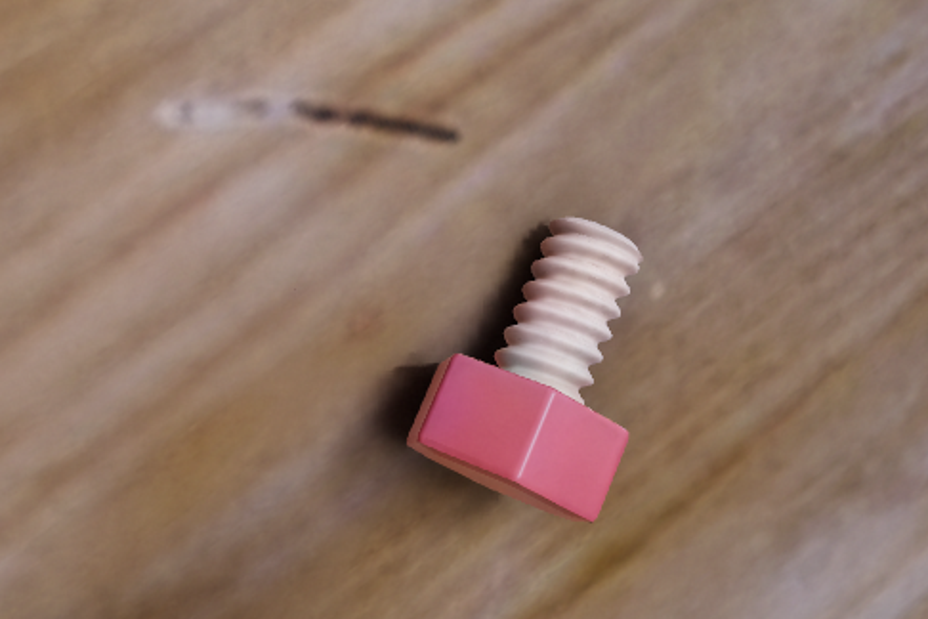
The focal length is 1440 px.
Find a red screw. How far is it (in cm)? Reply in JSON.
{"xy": [539, 453], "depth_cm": 16.1}
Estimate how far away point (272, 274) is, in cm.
17.1
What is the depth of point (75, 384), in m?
0.165
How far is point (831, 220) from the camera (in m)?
0.201
